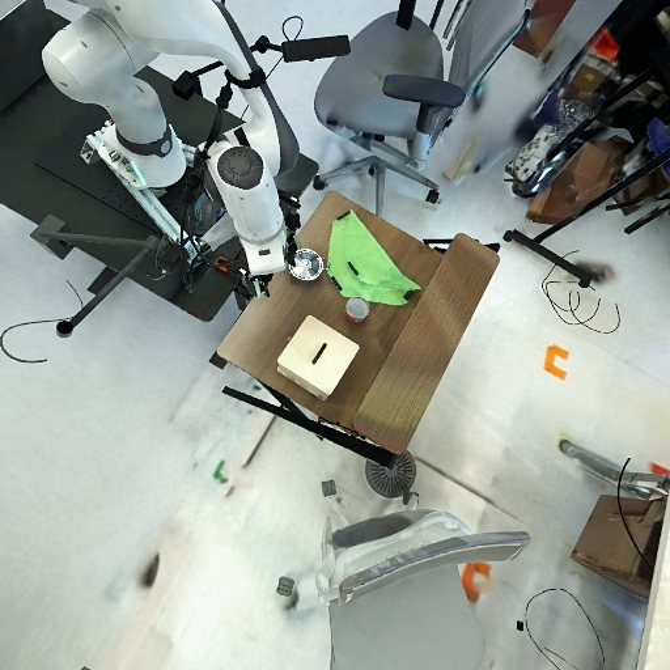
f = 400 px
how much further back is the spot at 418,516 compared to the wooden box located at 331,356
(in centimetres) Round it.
28 centimetres

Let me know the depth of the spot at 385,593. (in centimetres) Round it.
119 centimetres

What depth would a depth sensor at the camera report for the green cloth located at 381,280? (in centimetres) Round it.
120 centimetres

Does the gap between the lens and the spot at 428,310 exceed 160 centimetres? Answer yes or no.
No

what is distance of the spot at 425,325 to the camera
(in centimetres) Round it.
104 centimetres

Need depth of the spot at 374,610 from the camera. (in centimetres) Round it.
117 centimetres

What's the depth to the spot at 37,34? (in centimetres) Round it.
109 centimetres

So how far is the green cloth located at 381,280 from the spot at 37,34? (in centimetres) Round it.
115 centimetres

